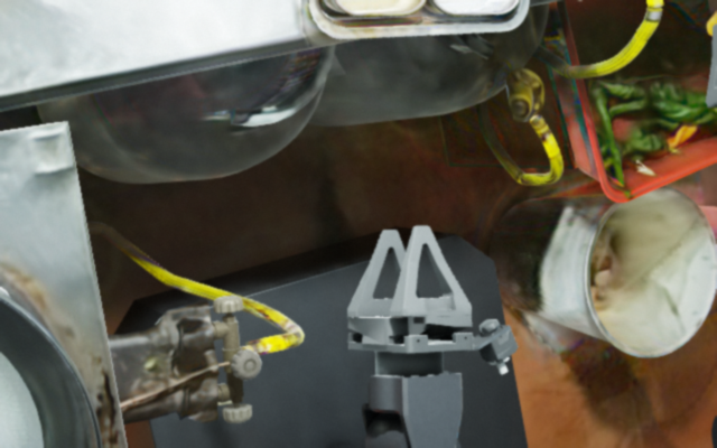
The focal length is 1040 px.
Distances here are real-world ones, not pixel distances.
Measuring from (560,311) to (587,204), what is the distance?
0.638ft

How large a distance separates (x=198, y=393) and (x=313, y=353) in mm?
581

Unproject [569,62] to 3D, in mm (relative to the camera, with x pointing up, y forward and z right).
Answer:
(232, 1497, 303)

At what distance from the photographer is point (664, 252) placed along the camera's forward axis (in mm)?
1921

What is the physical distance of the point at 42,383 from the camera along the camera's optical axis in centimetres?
79.0

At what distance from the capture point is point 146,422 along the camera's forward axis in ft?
4.911

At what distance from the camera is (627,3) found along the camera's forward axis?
63.80 inches

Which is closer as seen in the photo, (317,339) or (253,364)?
(253,364)

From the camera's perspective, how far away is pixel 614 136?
1619 millimetres

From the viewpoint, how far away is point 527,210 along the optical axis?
1958 mm

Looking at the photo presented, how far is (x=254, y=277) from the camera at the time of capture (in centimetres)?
165.4

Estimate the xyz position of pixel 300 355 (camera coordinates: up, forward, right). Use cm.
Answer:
(-19.8, 157.0, -8.7)

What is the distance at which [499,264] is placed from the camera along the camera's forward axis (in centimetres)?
196.7

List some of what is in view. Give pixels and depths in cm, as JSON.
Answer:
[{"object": "gas hose", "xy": [290, 327], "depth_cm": 110.5}, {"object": "gas valve knob", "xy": [243, 409], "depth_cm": 101.8}]

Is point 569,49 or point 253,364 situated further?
point 569,49

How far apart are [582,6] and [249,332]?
0.700m

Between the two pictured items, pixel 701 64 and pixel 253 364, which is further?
pixel 701 64

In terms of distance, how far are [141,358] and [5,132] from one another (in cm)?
25.5
